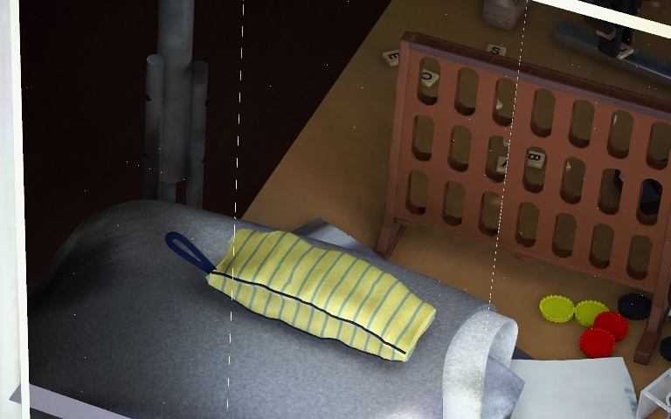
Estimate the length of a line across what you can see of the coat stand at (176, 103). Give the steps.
True size ≈ 7.1 cm
Edges: (145, 103), (206, 104)
Size in the image = √((206 - 145)² + (104 - 103)²) = 61 px
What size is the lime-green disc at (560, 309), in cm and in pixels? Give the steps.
True size ≈ 3.2 cm
Edges: (539, 309), (574, 309)
Size in the image = 574 - 539 = 35 px
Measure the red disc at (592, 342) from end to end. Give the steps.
True size ≈ 3.1 cm
Edges: (579, 342), (614, 342)
Size in the image = 614 - 579 = 35 px
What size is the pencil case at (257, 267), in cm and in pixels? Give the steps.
True size ≈ 22.6 cm
Edges: (167, 233), (424, 331)
Size in the image = √((424 - 167)² + (331 - 233)²) = 275 px
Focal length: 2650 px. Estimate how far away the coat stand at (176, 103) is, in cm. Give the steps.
Distance = focal length × true size / size in the image = 2650 × 7.1 / 61 = 308.4 cm
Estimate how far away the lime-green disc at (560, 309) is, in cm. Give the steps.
Distance = focal length × true size / size in the image = 2650 × 3.2 / 35 = 242.3 cm
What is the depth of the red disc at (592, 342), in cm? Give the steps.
Distance = focal length × true size / size in the image = 2650 × 3.1 / 35 = 234.7 cm
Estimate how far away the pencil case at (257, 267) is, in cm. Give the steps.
Distance = focal length × true size / size in the image = 2650 × 22.6 / 275 = 217.8 cm
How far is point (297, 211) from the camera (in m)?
2.463
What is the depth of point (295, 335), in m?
2.203
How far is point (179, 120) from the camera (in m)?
3.023
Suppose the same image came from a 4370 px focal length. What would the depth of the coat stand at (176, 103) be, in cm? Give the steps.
Distance = focal length × true size / size in the image = 4370 × 7.1 / 61 = 508.6 cm
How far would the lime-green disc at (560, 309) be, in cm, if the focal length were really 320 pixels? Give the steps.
Distance = focal length × true size / size in the image = 320 × 3.2 / 35 = 29.3 cm
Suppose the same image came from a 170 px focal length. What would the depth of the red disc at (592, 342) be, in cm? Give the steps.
Distance = focal length × true size / size in the image = 170 × 3.1 / 35 = 15.1 cm
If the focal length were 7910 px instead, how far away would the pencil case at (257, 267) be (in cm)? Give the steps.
Distance = focal length × true size / size in the image = 7910 × 22.6 / 275 = 650.1 cm
